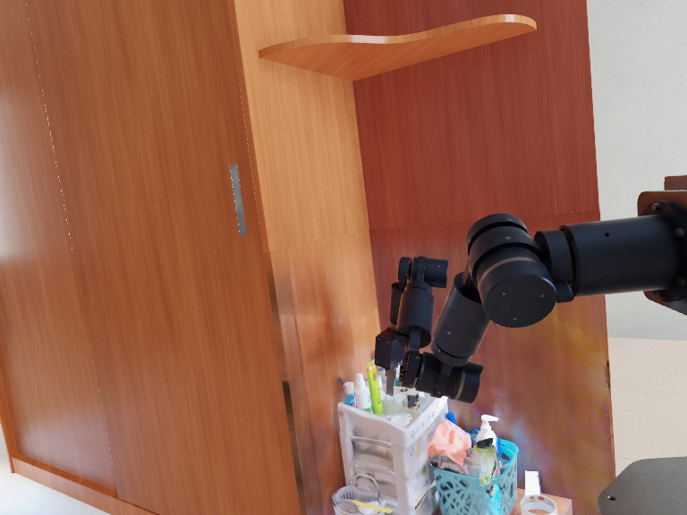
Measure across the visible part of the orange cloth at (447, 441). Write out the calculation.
Real span ≈ 9.1 cm
Opposite edges: (433, 436), (466, 449)
Span in pixels = √((466 - 433)² + (449 - 436)²) = 35 px
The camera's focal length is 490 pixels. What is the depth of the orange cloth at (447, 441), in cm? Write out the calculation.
Depth = focal length · real span / span in pixels = 490 · 9.1 / 35 = 127.4 cm
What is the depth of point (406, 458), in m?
1.173
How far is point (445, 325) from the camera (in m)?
0.829
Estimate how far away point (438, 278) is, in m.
1.098
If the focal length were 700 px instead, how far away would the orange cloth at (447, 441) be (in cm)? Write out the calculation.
Depth = focal length · real span / span in pixels = 700 · 9.1 / 35 = 182.0 cm
